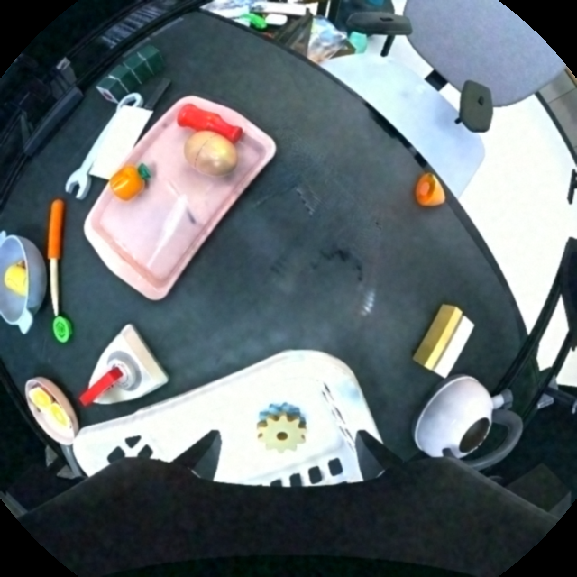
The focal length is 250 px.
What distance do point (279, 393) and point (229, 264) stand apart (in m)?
0.146

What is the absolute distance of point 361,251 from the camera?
0.821 feet

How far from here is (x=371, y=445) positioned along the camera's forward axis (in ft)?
0.308

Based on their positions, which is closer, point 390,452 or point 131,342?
point 390,452

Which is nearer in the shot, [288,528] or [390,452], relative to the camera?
[288,528]

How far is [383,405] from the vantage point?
26.3 centimetres

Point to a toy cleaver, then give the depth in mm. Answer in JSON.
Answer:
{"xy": [132, 118], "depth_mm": 214}

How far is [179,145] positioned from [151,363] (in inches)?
9.69

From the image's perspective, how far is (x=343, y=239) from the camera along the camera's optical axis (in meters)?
0.248

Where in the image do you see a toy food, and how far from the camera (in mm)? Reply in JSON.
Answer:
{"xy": [41, 396], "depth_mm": 212}

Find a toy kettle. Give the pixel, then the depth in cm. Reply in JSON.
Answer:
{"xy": [453, 429], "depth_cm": 20.7}

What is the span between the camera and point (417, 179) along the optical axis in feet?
0.818

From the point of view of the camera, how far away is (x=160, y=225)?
0.766ft

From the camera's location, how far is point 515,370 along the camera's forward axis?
0.866 feet

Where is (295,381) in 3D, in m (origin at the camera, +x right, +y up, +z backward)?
(0.007, -0.099, -0.249)

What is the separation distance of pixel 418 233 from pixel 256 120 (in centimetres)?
22.9

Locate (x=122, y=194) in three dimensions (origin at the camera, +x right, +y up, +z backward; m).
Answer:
(-0.172, 0.097, -0.201)

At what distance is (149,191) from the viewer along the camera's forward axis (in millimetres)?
230

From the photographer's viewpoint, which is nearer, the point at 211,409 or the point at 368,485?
the point at 368,485

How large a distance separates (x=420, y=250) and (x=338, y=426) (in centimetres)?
22.0
